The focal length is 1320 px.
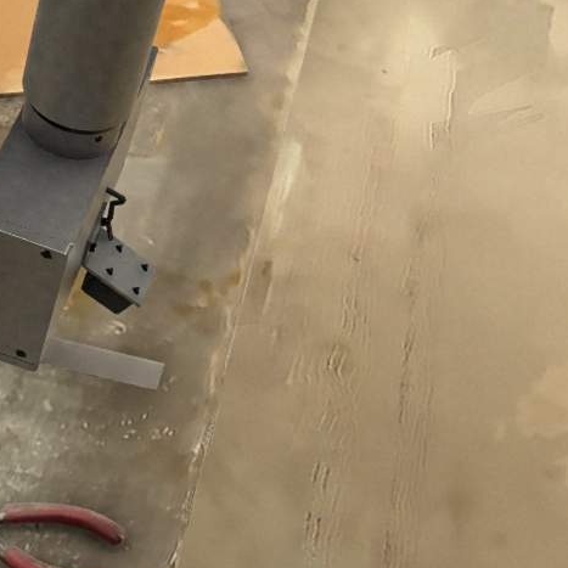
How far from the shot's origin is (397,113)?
8.004 feet

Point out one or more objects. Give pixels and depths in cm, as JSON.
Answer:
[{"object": "grey knife blade", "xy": [116, 365], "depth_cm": 69.5}]

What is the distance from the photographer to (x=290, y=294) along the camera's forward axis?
2.086 meters

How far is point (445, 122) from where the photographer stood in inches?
96.30

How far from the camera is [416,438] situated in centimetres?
193.2

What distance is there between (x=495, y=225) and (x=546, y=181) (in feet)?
0.562

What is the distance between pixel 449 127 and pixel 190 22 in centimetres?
154.2

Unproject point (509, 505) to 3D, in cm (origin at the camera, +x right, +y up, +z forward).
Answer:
(32.3, -31.7, 187.7)

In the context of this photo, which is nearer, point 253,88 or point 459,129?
point 253,88

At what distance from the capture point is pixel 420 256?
86.37 inches

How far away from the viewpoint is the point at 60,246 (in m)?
0.533

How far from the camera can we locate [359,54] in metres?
2.544

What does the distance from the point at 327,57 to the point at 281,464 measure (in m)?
0.955

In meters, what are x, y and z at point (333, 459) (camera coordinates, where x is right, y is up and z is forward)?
(0.071, -0.251, 1.883)

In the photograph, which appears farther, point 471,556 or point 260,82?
point 471,556

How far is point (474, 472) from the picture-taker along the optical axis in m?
1.907

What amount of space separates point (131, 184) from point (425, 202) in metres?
1.497

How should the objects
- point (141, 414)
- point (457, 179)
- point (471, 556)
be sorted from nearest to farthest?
1. point (141, 414)
2. point (471, 556)
3. point (457, 179)
